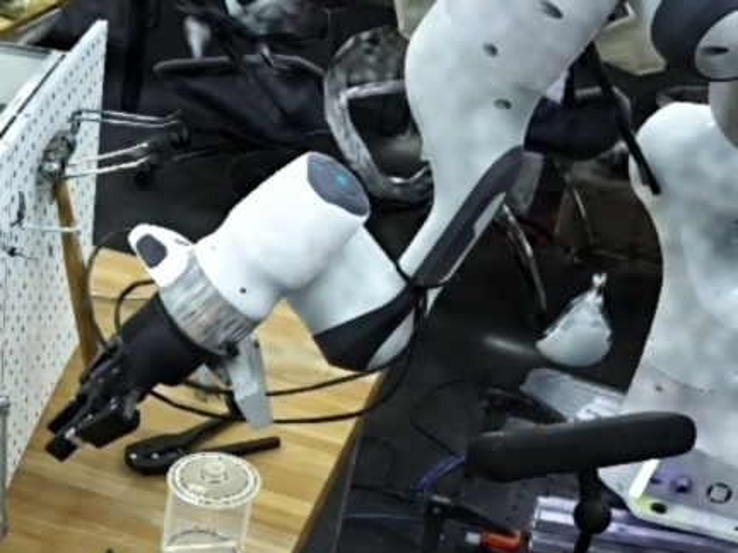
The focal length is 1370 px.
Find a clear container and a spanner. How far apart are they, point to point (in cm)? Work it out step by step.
Clear container: pixel (197, 483), depth: about 133.9 cm
Spanner: pixel (4, 516), depth: about 129.4 cm
Offset in the image plane: about 18.5 cm
Depth offset = 133.9 - 129.4 = 4.5 cm
Distance = sqrt(offset in the image plane^2 + depth offset^2) = sqrt(18.5^2 + 4.5^2) = 19.0 cm
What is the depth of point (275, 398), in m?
1.695
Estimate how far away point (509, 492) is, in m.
1.487
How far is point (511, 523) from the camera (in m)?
1.438
